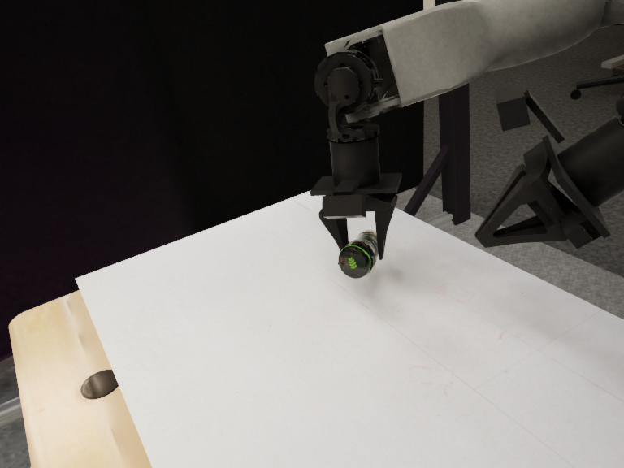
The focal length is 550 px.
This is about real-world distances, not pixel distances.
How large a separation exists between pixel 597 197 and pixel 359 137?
0.25 meters

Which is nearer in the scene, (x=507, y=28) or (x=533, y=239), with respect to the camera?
(x=533, y=239)

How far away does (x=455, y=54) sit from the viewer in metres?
0.61

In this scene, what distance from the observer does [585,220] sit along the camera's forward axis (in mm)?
451

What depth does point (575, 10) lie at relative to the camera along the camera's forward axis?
0.63 m

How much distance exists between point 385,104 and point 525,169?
18.7 cm

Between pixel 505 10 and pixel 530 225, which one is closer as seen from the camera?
pixel 530 225

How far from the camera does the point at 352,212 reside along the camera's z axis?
1.886 feet

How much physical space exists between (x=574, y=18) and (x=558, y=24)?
0.072ft

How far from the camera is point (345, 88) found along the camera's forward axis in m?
0.59

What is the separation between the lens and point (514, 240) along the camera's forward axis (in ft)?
1.69

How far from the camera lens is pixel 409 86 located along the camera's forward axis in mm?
610

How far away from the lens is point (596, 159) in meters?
0.45

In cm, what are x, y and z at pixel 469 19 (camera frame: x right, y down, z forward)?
(17.3, -23.6, 60.7)

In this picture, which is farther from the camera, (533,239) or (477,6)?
(477,6)

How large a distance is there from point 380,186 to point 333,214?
0.292ft

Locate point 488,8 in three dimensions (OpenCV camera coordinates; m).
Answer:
(0.198, -0.252, 0.617)
